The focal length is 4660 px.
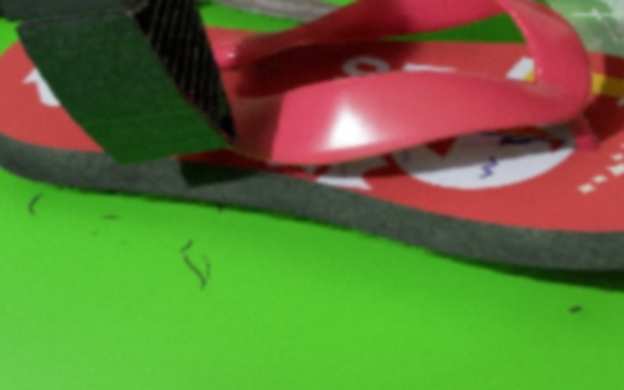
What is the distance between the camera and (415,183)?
0.96 metres

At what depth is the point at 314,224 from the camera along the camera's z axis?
981mm

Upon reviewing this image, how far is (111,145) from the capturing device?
0.94 metres

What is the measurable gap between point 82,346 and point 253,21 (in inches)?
5.83

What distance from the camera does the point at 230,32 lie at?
1022 mm

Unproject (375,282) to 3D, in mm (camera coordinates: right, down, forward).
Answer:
(13, 18, 961)

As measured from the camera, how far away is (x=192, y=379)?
0.93 metres

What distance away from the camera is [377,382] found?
928mm

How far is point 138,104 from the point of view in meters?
0.93

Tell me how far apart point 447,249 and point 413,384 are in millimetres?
35

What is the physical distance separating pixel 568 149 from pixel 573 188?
1.7 cm

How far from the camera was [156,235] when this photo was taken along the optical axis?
97.4 cm

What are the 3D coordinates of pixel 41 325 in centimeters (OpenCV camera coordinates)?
(-5.5, 2.6, 94.0)

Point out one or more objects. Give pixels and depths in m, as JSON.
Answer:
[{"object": "red flip flop", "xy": [616, 134], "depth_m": 0.970}]

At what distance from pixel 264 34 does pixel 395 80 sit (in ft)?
0.21
